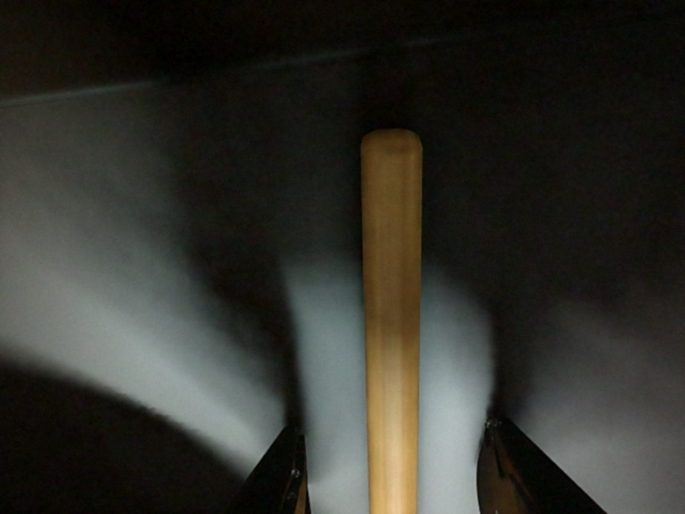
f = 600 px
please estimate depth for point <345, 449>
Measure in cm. 9.5 cm, roughly.
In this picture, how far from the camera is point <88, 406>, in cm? It's roughly 9.2 cm from the lens.
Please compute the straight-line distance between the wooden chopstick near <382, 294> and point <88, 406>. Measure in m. 0.051 m or so.
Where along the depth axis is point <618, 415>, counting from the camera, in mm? It's about 91 mm away.
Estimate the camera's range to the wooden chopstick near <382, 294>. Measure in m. About 0.073 m.
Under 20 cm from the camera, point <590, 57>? Yes
